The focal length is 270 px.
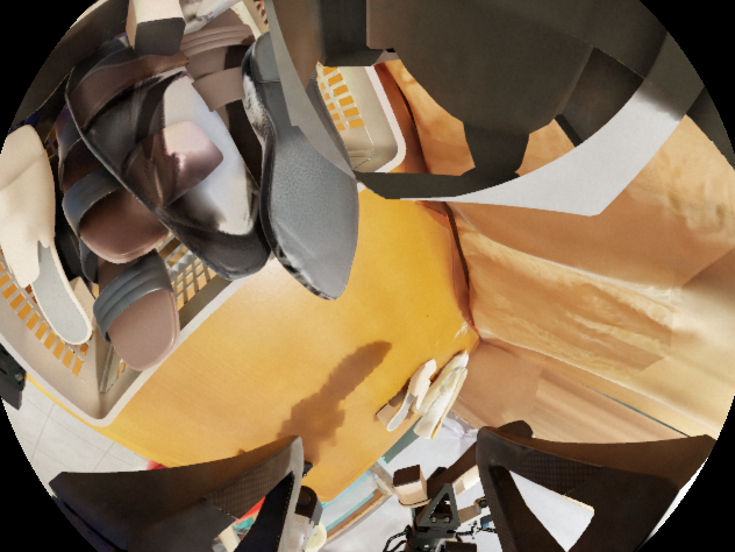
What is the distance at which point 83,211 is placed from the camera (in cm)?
10.0

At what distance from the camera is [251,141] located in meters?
0.23

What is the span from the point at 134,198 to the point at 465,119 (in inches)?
9.18

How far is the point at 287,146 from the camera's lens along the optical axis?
0.17m

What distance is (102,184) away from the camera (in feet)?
0.36

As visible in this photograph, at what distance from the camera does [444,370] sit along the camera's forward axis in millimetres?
739

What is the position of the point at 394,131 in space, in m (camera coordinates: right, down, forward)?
(0.028, -0.148, 0.245)

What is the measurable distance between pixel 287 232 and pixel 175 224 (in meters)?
0.08

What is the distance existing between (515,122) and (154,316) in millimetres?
237

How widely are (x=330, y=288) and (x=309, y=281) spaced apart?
0.71 inches

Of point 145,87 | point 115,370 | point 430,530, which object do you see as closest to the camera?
point 145,87

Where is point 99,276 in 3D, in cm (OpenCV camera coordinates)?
(-24.2, 0.1, 15.4)

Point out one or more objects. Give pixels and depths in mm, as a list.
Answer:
- shoe (199, 209): 159 mm

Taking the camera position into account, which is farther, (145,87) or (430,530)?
(430,530)

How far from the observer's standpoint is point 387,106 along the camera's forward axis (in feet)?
0.76

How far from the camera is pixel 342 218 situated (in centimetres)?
20.2

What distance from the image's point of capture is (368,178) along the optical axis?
1.9 cm

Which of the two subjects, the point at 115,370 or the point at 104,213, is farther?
the point at 115,370
